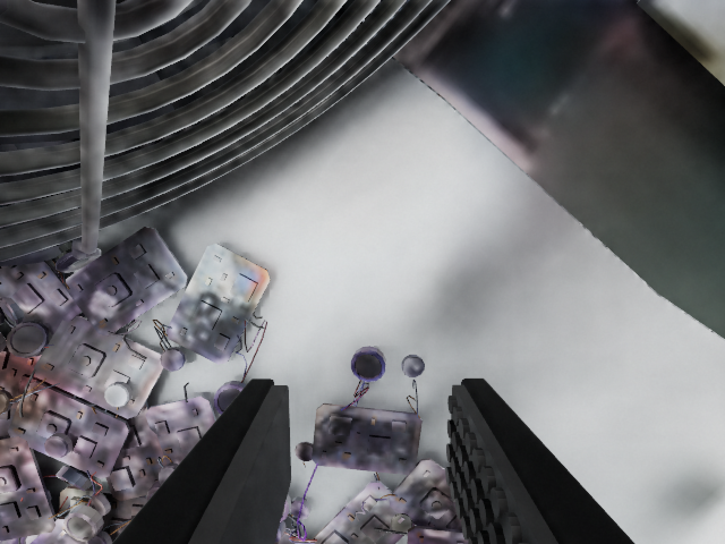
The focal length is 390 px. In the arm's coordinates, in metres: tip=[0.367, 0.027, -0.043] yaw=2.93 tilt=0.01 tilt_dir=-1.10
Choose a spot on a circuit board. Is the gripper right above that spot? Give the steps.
Circuit board: pixel (361, 430)
Where the gripper would land: (367, 392)
Gap right in the picture ~ -0.001 m
Gap up in the picture ~ -0.008 m
Picture right, in the arm's axes = (cos(yaw), sin(yaw)) = (cos(2.93), sin(2.93)) = (-0.978, 0.210)
Picture up, in the arm's axes = (-sin(yaw), cos(yaw)) = (-0.210, -0.978)
Move = gap right * picture right + gap up * picture up = -0.001 * (-0.978, 0.210) + (-0.008) * (-0.210, -0.978) = (0.003, 0.008) m
Goal = tip + move = (0.367, 0.027) + (0.003, 0.008) = (0.370, 0.035) m
Distance to move = sqrt(0.003**2 + 0.008**2) = 0.009 m
Lined up (within 0.02 m)? 0.009 < 0.02, so yes
